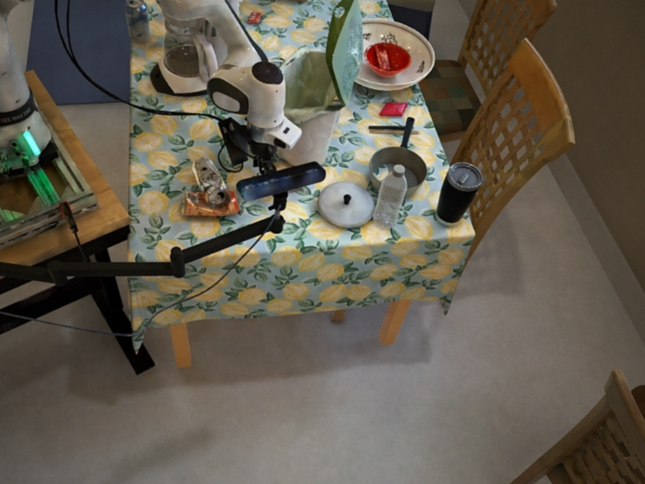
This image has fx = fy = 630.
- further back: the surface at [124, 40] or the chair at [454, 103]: the surface at [124, 40]
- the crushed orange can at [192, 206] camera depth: 1.6 meters
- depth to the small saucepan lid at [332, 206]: 1.7 meters
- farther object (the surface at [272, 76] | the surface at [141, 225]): the surface at [141, 225]
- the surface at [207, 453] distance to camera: 2.0 meters
